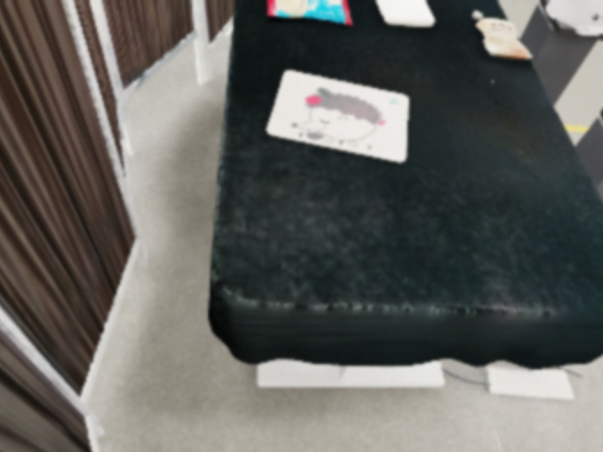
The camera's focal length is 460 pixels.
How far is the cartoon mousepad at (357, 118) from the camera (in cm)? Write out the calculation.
True span: about 25.6 cm
Opposite edges: (276, 102), (407, 129)
Span in pixels = sqrt((407 - 276)^2 + (129 - 102)^2) = 134 px
Distance from the camera = focal length * true span / span in pixels = 460 * 25.6 / 134 = 87.9 cm
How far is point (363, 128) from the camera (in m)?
0.87
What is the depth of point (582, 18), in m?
1.20
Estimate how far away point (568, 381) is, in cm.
141.5
